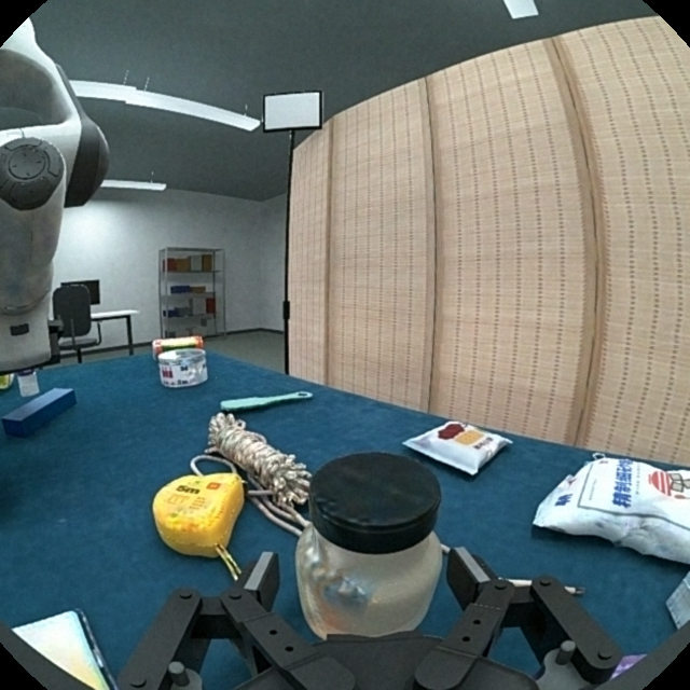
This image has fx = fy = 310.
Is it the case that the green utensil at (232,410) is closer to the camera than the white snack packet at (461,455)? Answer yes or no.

No.

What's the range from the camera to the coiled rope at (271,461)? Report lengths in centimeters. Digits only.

26.0

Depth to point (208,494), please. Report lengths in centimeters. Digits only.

20.7

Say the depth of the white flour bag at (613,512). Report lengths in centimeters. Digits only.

15.2

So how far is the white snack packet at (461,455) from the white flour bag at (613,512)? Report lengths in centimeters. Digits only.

17.0

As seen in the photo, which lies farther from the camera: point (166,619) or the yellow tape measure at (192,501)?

yellow tape measure at (192,501)

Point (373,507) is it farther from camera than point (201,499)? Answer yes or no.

No.

